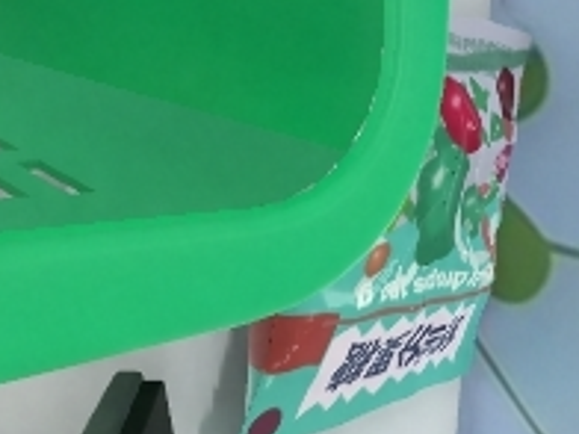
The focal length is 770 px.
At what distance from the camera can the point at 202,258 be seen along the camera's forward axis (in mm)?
86

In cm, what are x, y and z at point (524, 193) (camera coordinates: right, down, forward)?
(9.6, -1.0, 30.3)

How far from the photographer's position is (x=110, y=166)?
100 millimetres

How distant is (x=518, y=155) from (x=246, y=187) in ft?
0.747

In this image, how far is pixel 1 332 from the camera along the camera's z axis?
72 mm

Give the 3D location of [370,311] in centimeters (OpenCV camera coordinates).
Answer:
(2.6, 2.8, 23.0)

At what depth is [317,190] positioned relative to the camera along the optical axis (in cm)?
9.9

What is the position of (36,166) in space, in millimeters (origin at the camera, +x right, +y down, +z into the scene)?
(-29, -6, 97)

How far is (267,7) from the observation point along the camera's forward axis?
0.113 metres

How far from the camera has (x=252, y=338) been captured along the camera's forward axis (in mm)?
225

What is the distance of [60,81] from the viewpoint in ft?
0.422

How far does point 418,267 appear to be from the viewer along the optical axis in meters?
0.252

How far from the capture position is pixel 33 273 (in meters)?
0.073
